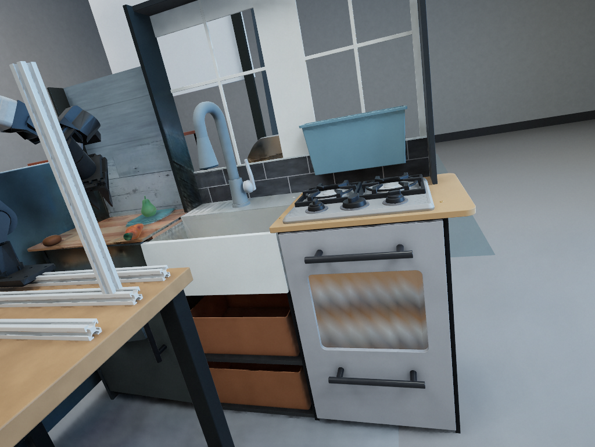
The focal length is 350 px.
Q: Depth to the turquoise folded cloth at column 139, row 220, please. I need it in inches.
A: It's 38.4 in away.
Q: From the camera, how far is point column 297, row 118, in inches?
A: Looks like 35.3 in.
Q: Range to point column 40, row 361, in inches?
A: The depth is 16.2 in.
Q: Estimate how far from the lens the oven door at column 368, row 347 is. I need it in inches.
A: It's 30.0 in away.
